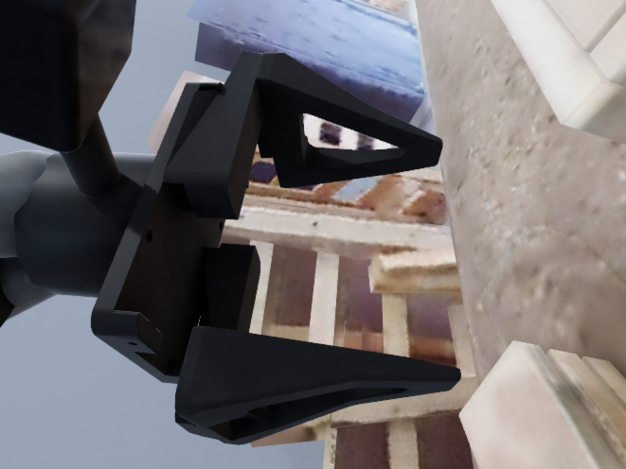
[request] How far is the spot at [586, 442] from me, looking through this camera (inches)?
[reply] 7.9 inches
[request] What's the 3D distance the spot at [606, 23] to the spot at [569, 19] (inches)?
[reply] 0.8 inches
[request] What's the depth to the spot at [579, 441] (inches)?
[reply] 7.9 inches
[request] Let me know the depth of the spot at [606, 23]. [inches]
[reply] 5.6 inches
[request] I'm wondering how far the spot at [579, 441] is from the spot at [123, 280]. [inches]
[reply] 8.1 inches
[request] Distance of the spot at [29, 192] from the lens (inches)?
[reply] 5.7 inches
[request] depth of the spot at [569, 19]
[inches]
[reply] 6.3 inches
